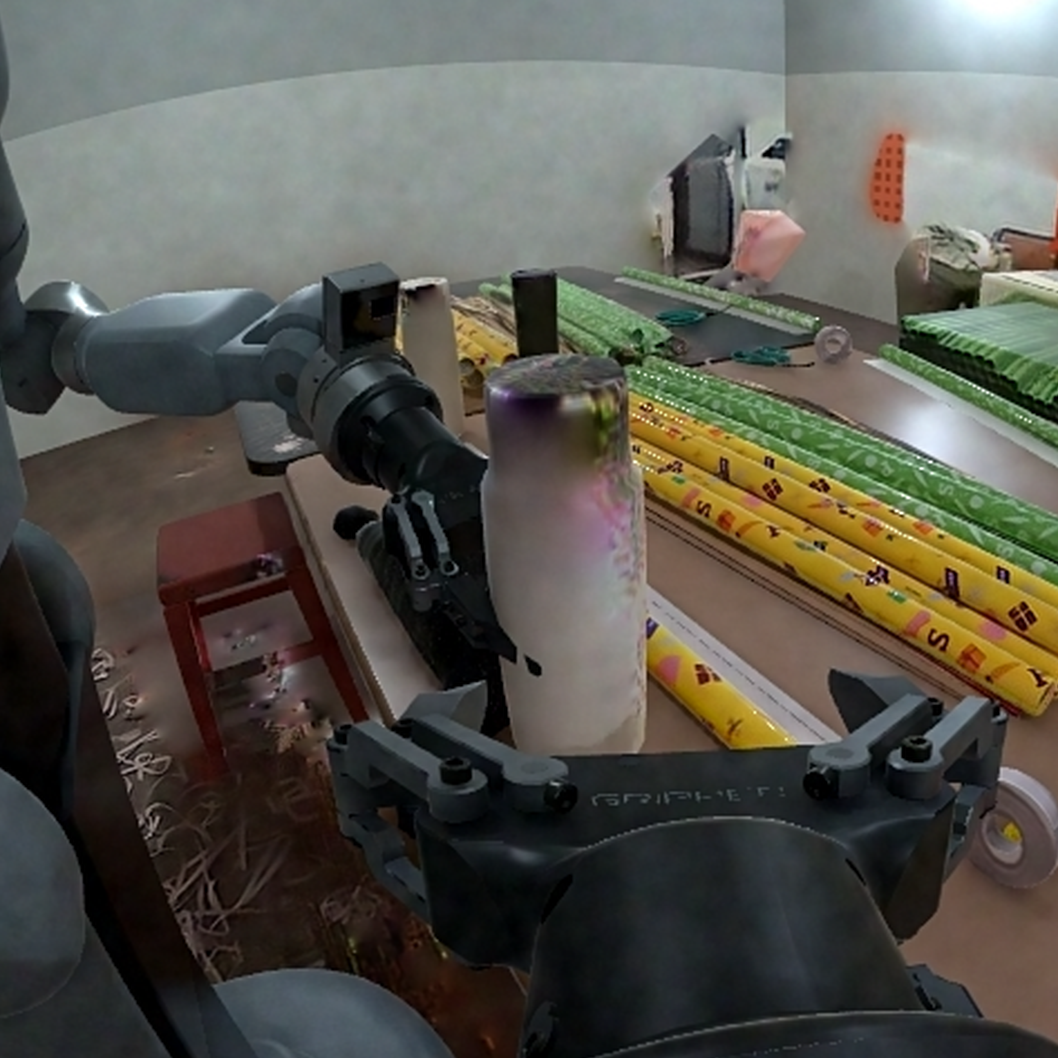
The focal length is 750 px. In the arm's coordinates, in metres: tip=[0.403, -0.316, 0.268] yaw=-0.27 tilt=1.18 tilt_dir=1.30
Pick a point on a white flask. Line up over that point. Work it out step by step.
White flask: pixel (567, 470)
Going straight down, the gripper lands at: (653, 961)
Gap right in the image ≈ -0.029 m
Gap up in the image ≈ 0.074 m
Image right, in the arm's axes = (cos(yaw), sin(yaw)) = (cos(-0.27), sin(-0.27)) = (0.964, -0.267)
Image up, in the arm's axes = (-sin(yaw), cos(yaw)) = (0.267, 0.964)
Move = gap right × image right + gap up × image up = -0.029 × (0.964, -0.267) + 0.074 × (0.267, 0.964) = (-0.008, 0.079) m
New position = tip + move = (0.403, -0.316) + (-0.008, 0.079) = (0.395, -0.237) m
Length of the move = √((-0.008)² + 0.079²) = 0.079 m
Lined up already (within 0.02 m)? 0.079 ≥ 0.02, so no
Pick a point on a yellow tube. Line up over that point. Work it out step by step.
Yellow tube: pixel (1032, 620)
Going straight down, the gripper lands at: (653, 961)
Gap right in the image ≈ 0.285 m
Gap up in the image ≈ 0.204 m
Image right, in the arm's axes = (cos(yaw), sin(yaw)) = (cos(-0.27), sin(-0.27)) = (0.964, -0.267)
Image up, in the arm's axes = (-sin(yaw), cos(yaw)) = (0.267, 0.964)
Move = gap right × image right + gap up × image up = 0.285 × (0.964, -0.267) + 0.204 × (0.267, 0.964) = (0.329, 0.121) m
New position = tip + move = (0.403, -0.316) + (0.329, 0.121) = (0.732, -0.195) m
Length of the move = √(0.329² + 0.121²) = 0.351 m
Lined up already (within 0.02 m)? 0.351 ≥ 0.02, so no
